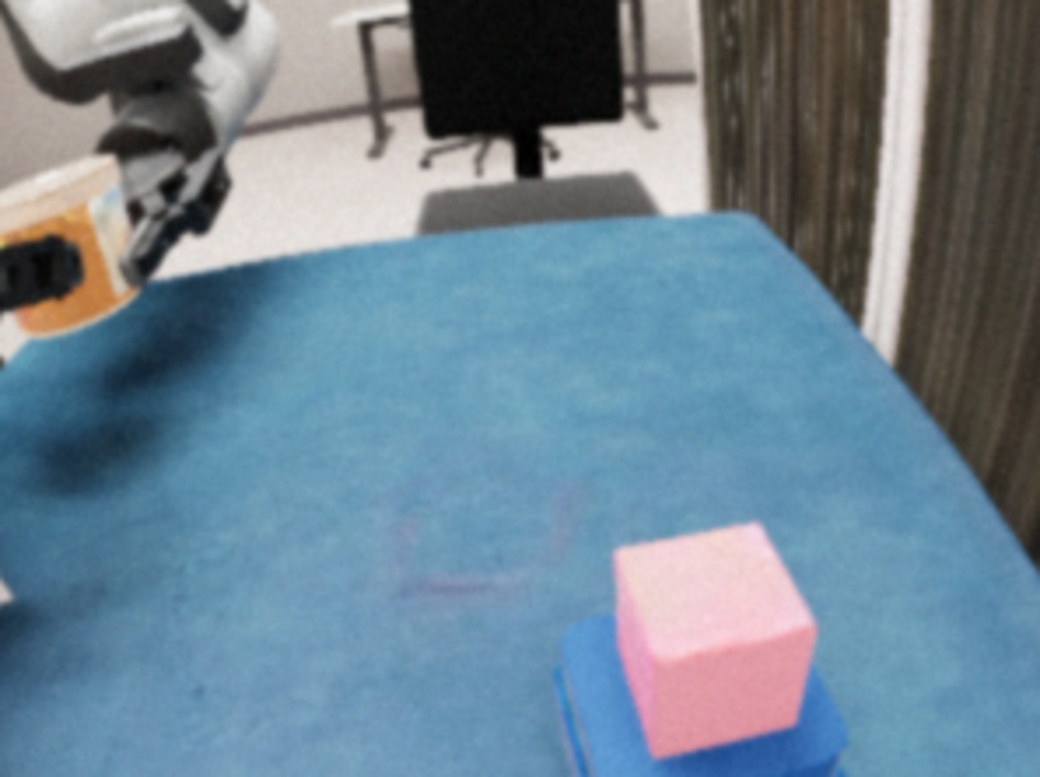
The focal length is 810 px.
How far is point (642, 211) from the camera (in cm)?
130.4
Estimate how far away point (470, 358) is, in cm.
44.5
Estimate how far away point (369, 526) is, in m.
0.33
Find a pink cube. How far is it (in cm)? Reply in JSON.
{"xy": [702, 645], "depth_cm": 15.8}
